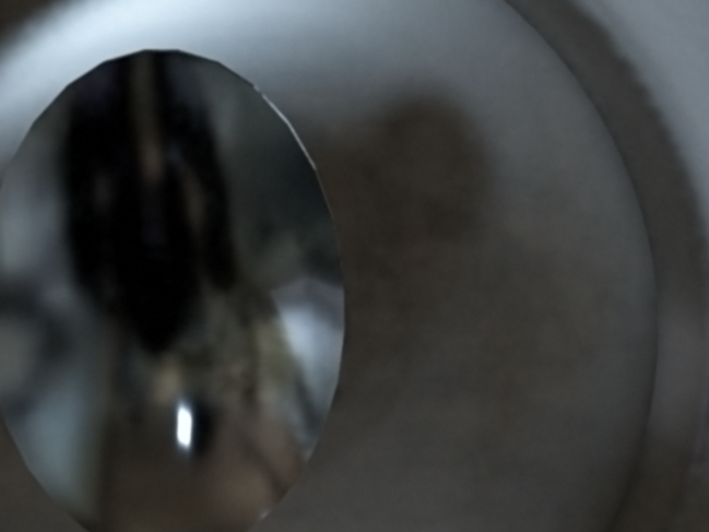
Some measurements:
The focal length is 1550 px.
Between the spoon at x=152, y=169 and the point at x=383, y=403, how much farther out is the latter, in inches? Format: JSON
=> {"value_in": 7.3}
Let me know the depth of the point at x=509, y=316. [inches] Format: JSON
=> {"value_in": 12.4}
quick q: the point at x=229, y=181 farther from cam than the point at x=141, y=37? Format: JSON
=> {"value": false}
Please report the distance between the lens and the point at x=68, y=107. [inches] Format: JSON
=> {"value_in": 5.0}
How far does the point at x=81, y=314 lie from the point of view of this shot, in inches? Format: JSON
=> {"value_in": 5.4}
